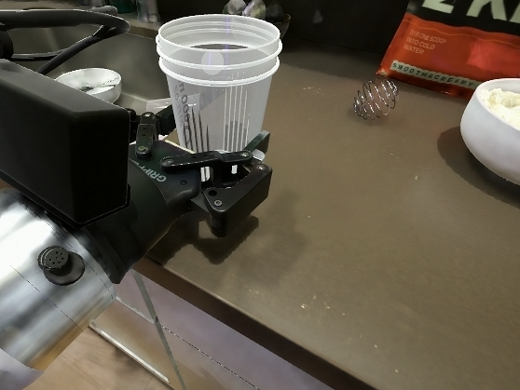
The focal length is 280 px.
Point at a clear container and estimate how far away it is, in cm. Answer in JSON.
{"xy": [232, 95], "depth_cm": 19.6}
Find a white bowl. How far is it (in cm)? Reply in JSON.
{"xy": [499, 146], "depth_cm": 26.0}
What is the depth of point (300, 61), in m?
0.534
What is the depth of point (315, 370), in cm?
19.4
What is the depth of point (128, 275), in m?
0.311
